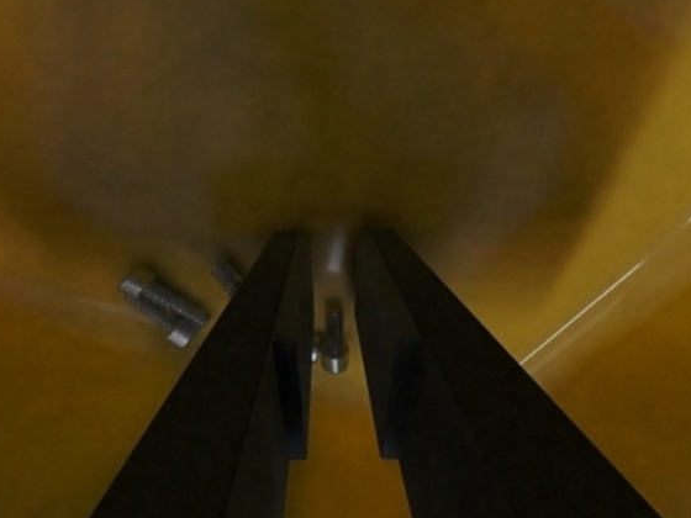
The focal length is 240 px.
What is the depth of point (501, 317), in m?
0.077
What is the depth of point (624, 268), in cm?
6.9
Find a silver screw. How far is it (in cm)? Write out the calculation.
Position in the image: (338, 363)
Opposite edges: (334, 303), (334, 373)
Span in pixels = 373 - 303 = 70 px
Actual span ≈ 2.2 cm
Depth = focal length * actual span / span in pixels = 240 * 2.2 / 70 = 7.5 cm
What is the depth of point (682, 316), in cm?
6.2
